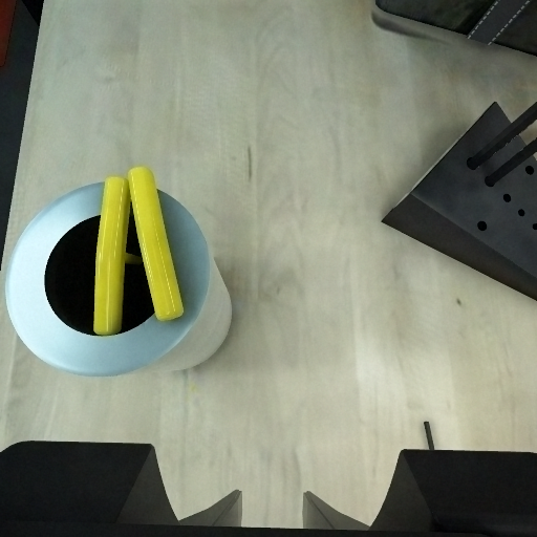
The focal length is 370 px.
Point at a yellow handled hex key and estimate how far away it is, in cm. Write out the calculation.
Location: (154, 262)
Edges: (137, 166), (170, 319)
Size in the image = sqrt((170 - 137)^2 + (319 - 166)^2) = 157 px
Actual size ≈ 7.8 cm
Depth = focal length * actual size / size in the image = 370 * 7.8 / 157 = 18.4 cm
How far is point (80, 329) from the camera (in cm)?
18.8
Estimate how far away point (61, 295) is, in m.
0.198
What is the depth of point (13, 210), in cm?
35.7
